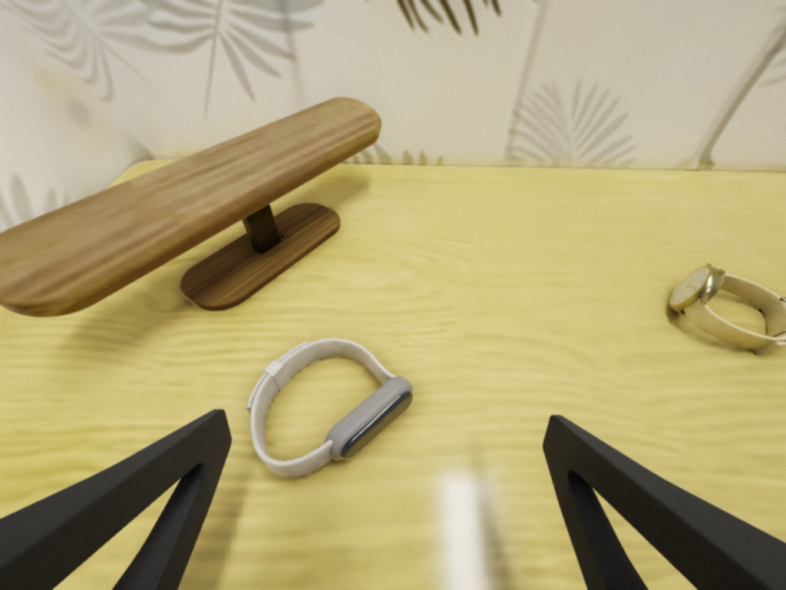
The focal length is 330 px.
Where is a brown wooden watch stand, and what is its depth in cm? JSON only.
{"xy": [76, 240], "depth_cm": 15.8}
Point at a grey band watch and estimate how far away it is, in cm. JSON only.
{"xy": [378, 418], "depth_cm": 15.1}
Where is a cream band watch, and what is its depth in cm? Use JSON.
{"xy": [691, 289], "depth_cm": 20.3}
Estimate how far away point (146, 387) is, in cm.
18.2
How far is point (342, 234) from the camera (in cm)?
27.4
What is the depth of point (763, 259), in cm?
25.1
